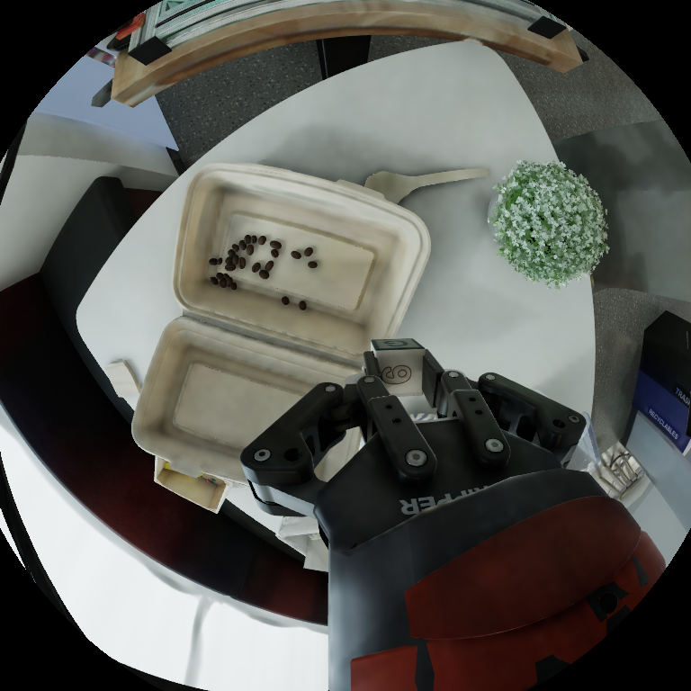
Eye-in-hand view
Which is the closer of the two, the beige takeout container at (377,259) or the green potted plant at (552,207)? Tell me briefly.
Pretty sure it's the green potted plant.

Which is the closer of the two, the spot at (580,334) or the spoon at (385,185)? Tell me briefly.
Pretty sure it's the spoon at (385,185).

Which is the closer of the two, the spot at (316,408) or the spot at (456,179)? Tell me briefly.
Pretty sure it's the spot at (316,408).

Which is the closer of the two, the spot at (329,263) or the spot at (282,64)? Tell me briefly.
Pretty sure it's the spot at (329,263).

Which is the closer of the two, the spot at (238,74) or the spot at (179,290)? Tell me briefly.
Pretty sure it's the spot at (179,290).

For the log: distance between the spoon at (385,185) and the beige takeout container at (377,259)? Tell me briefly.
Around 8.0 centimetres.

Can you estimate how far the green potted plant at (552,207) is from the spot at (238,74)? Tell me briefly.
That's roughly 123.9 centimetres.

